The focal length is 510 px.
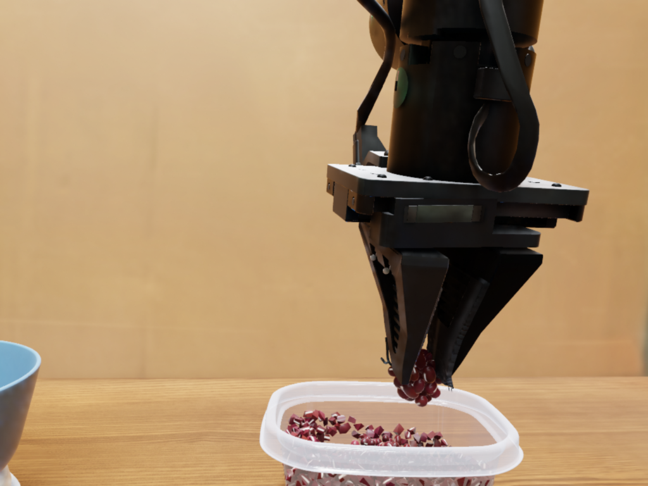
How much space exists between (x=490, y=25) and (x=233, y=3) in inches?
20.16

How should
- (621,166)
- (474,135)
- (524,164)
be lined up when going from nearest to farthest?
(524,164)
(474,135)
(621,166)

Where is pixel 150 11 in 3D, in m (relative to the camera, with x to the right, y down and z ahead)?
(-0.201, -0.269, 0.588)

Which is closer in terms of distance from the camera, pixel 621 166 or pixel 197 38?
pixel 197 38

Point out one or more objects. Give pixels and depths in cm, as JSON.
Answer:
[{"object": "dark red beans", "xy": [303, 429], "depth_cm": 34.9}]

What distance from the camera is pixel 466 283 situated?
234mm

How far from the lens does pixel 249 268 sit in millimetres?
621

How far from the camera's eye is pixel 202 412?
51.3 cm

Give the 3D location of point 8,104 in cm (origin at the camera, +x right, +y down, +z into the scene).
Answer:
(-35.6, -15.6, 57.2)

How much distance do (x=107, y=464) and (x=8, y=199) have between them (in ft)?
1.125

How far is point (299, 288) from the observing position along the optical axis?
2.072 ft

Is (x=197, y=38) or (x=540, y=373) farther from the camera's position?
(x=540, y=373)

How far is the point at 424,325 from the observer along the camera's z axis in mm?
224

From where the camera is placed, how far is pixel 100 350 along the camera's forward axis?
0.602 m

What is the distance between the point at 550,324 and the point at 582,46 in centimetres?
37.0

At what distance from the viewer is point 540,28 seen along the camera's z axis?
657mm

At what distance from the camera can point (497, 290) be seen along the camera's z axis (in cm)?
21.9

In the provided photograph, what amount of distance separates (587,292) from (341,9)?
491 mm
